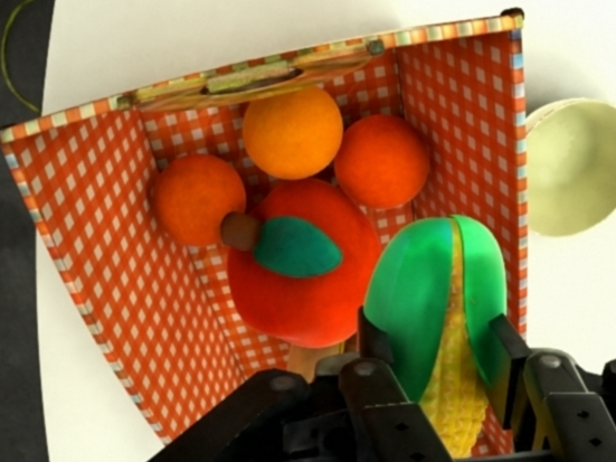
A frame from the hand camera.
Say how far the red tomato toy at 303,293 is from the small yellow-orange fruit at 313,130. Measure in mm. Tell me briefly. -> About 70 millimetres apart.
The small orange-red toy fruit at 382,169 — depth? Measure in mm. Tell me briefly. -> Roughly 253 millimetres from the viewpoint.
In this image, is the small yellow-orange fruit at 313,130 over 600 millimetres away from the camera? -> no
